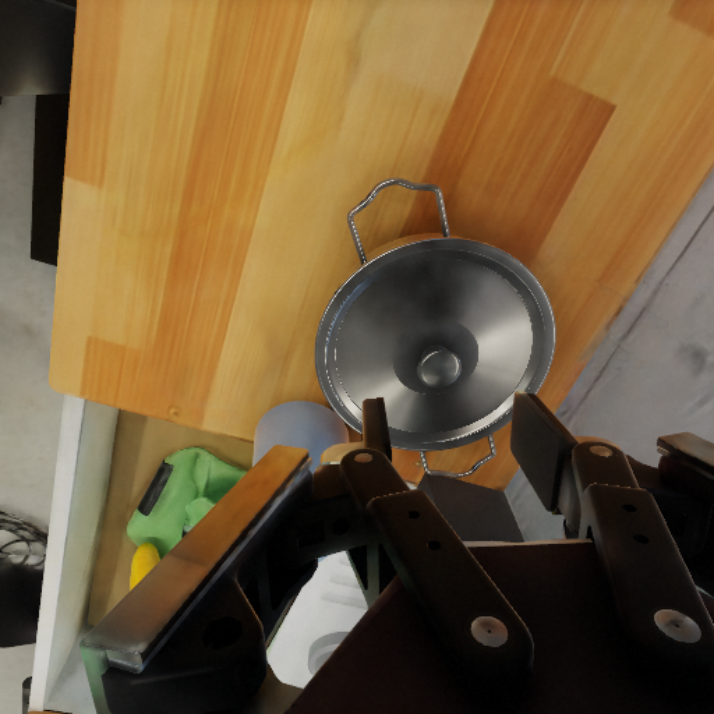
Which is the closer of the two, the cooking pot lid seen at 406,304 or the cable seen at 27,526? The cooking pot lid, I think.
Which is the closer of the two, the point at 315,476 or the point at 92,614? The point at 315,476, I think.
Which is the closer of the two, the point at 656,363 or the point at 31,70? The point at 656,363, I think.
